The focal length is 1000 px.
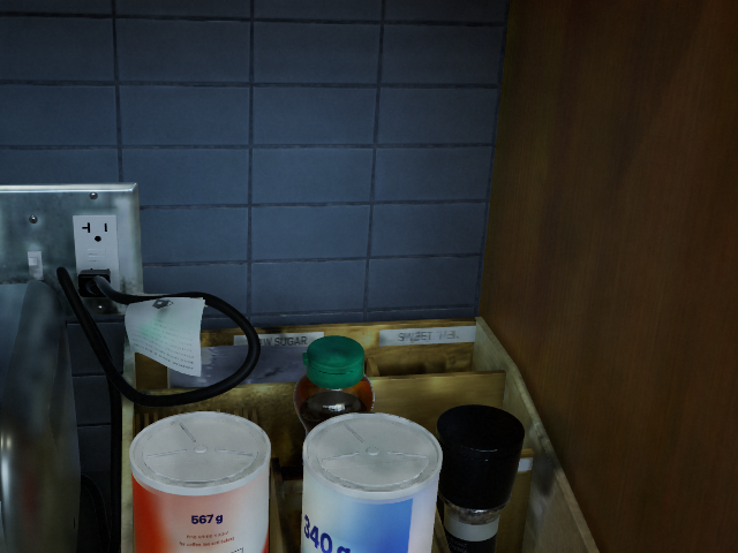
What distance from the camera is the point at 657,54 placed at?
1.787 feet

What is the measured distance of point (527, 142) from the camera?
29.08 inches

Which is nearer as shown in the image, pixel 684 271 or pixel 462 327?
pixel 684 271

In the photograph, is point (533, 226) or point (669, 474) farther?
point (533, 226)

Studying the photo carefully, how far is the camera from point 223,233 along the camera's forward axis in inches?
31.07

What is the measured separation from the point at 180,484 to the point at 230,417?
6.9cm

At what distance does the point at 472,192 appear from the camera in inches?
32.28

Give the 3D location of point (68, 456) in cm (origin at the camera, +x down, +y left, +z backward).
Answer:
(12.0, 19.9, -66.4)

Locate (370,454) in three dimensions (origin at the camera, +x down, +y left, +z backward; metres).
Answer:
(0.099, -0.001, -0.557)

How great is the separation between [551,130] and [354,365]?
0.696 ft

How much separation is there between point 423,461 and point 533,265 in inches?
9.14

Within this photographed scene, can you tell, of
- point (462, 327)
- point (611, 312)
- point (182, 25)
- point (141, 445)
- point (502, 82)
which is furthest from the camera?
point (462, 327)

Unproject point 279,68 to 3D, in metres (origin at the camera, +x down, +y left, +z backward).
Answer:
(-0.155, 0.067, -0.747)

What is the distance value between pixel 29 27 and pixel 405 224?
321 mm

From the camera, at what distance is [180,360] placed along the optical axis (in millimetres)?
666

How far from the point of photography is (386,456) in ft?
1.826

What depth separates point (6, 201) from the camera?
2.426 ft

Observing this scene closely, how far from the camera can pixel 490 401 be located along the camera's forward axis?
2.559 feet

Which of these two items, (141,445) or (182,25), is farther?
(182,25)

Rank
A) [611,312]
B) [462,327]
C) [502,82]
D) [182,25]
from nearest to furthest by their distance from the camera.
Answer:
[611,312], [182,25], [502,82], [462,327]

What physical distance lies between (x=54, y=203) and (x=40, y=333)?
14.9 cm

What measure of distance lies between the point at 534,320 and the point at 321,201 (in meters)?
0.194

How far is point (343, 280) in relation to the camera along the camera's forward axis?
827mm
